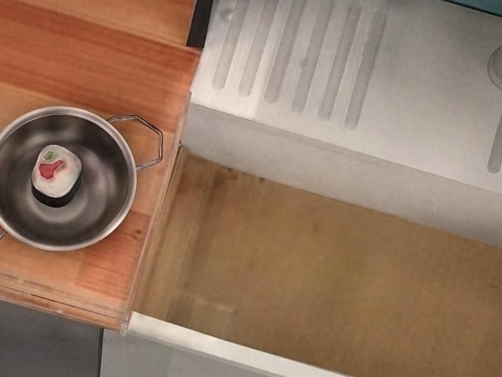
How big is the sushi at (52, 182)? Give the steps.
True span ≈ 3.8 cm
Opposite edges: (42, 203), (69, 151)
Span in the image = √((69 - 42)² + (203 - 151)²) = 59 px
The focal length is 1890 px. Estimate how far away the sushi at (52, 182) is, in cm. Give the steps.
Distance = focal length · true span / span in the image = 1890 · 3.8 / 59 = 121.7 cm
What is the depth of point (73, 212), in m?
1.193
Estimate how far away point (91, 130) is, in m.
1.193
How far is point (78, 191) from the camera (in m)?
1.198
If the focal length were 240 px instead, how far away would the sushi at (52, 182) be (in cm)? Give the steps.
Distance = focal length · true span / span in the image = 240 · 3.8 / 59 = 15.5 cm
